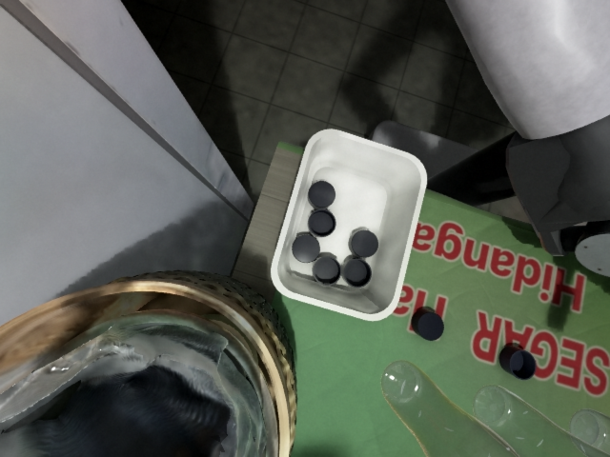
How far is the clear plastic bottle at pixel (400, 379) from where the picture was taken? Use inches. 11.3in.
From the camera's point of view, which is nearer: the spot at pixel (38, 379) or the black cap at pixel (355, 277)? The spot at pixel (38, 379).
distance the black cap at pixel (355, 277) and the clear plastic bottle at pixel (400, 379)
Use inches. 5.3in.
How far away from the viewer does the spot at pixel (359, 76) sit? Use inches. 46.3in.
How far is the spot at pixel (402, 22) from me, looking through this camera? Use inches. 48.3in.
